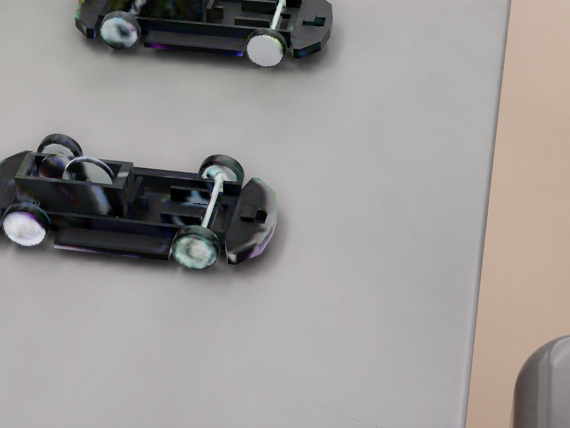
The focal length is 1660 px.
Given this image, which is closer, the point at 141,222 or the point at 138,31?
the point at 141,222

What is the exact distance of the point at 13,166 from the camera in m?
0.37

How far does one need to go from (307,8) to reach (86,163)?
0.10 metres

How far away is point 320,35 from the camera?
1.367ft

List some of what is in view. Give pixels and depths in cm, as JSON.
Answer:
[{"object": "axle", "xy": [265, 45], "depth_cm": 41.2}, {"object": "black toy component", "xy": [102, 186], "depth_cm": 35.6}]

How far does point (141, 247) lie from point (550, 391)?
24.67 inches

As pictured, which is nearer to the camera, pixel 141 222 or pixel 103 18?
pixel 141 222

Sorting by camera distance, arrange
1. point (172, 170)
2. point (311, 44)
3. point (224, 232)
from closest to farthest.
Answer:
1. point (224, 232)
2. point (172, 170)
3. point (311, 44)

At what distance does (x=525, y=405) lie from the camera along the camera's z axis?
947 mm

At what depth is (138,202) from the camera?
36.3cm

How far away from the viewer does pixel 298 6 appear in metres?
0.43

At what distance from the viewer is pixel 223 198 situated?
1.205 ft

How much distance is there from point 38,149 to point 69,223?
25 millimetres

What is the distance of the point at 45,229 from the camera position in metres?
0.35

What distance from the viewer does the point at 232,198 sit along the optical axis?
367 mm

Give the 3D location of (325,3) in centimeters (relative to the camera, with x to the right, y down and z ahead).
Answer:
(1.0, -5.5, 42.9)

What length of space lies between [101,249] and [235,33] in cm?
8.7

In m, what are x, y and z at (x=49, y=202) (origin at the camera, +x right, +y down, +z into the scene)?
(-0.051, -0.002, 0.361)
